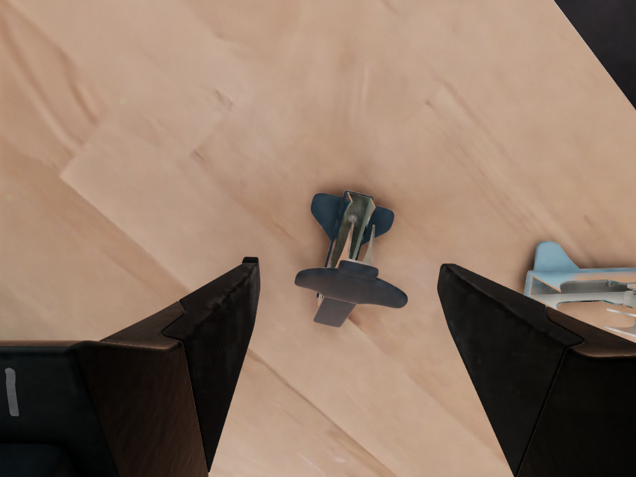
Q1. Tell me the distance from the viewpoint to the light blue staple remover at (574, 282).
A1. 14.6 centimetres

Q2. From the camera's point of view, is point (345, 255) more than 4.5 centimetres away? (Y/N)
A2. Y

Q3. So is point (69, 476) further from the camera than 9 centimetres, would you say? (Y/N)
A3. N

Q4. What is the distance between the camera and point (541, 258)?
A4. 14.6 centimetres

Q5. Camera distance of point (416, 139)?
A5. 13.8 centimetres

